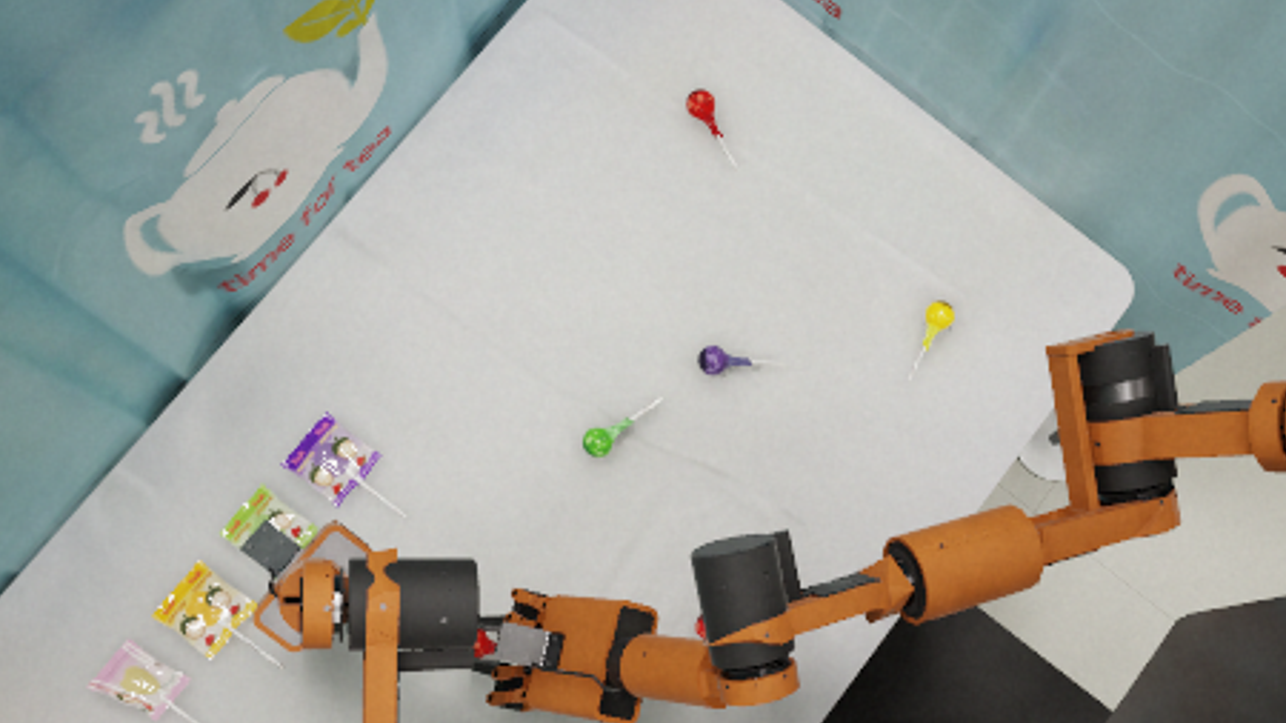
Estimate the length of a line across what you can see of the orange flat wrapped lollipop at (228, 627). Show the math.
True span ≈ 5.7 cm
Opposite edges: (206, 657), (250, 600)
Apparent span = √((250 - 206)² + (657 - 600)²) = 72 px
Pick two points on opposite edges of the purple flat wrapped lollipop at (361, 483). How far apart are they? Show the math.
True span ≈ 10.7 cm
Opposite edges: (302, 437), (404, 516)
Apparent span = √((404 - 302)² + (516 - 437)²) = 129 px
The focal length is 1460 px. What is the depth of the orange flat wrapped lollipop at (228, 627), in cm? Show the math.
Depth = focal length × true span / apparent span = 1460 × 5.7 / 72 = 115.6 cm
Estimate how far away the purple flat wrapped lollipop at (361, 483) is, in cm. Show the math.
Depth = focal length × true span / apparent span = 1460 × 10.7 / 129 = 121.1 cm
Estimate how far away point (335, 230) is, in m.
1.258
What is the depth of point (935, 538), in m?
0.949
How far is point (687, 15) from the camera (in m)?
1.332
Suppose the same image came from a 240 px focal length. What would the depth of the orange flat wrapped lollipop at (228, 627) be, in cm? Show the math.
Depth = focal length × true span / apparent span = 240 × 5.7 / 72 = 19.0 cm
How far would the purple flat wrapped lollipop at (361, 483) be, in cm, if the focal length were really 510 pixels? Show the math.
Depth = focal length × true span / apparent span = 510 × 10.7 / 129 = 42.3 cm
